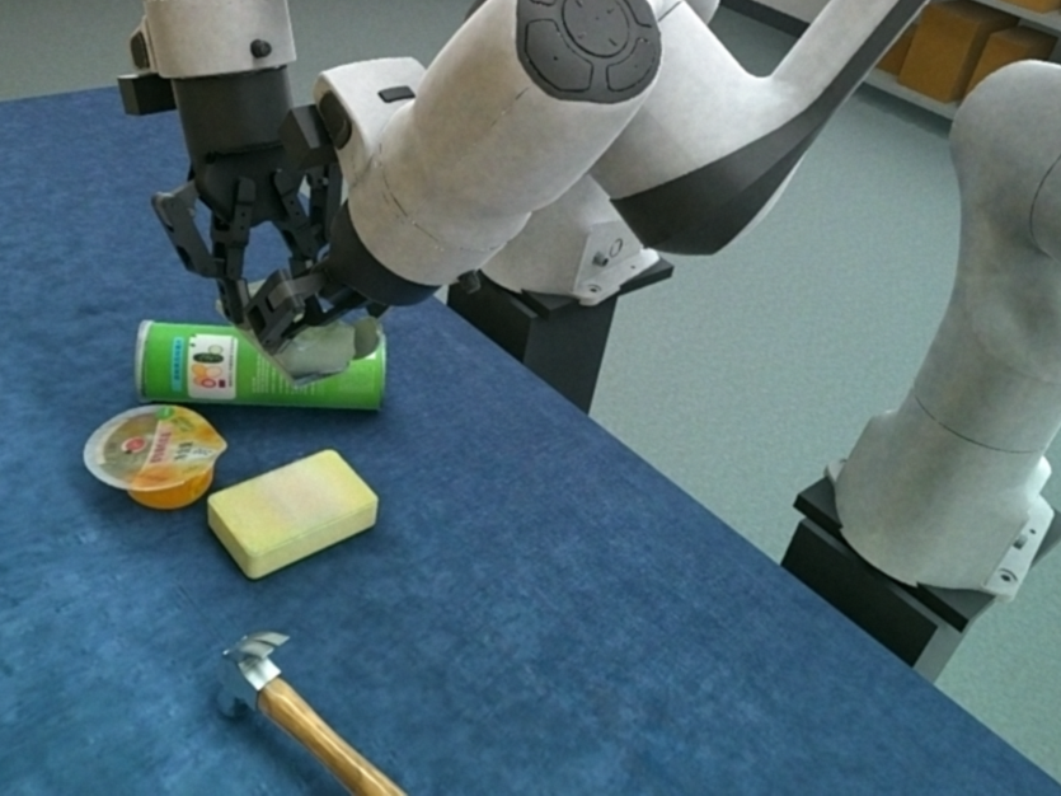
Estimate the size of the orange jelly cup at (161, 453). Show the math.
Actual span ≈ 9.4 cm
Edge pixels: (105, 422), (210, 481)
Span in the image = √((210 - 105)² + (481 - 422)²) = 120 px
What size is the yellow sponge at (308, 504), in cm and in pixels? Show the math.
Actual span ≈ 11.6 cm
Edge pixels: (221, 544), (362, 480)
Span in the image = √((362 - 221)² + (544 - 480)²) = 155 px
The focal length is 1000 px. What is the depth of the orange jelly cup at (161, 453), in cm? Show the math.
Depth = focal length × actual span / span in the image = 1000 × 9.4 / 120 = 78.3 cm
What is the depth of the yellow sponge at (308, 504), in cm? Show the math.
Depth = focal length × actual span / span in the image = 1000 × 11.6 / 155 = 74.8 cm
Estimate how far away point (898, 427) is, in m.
0.811
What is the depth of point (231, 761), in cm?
62.0
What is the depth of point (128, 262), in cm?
104.0
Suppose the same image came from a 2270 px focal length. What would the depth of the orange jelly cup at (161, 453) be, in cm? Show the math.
Depth = focal length × actual span / span in the image = 2270 × 9.4 / 120 = 177.8 cm
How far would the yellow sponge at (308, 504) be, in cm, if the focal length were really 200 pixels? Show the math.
Depth = focal length × actual span / span in the image = 200 × 11.6 / 155 = 15.0 cm
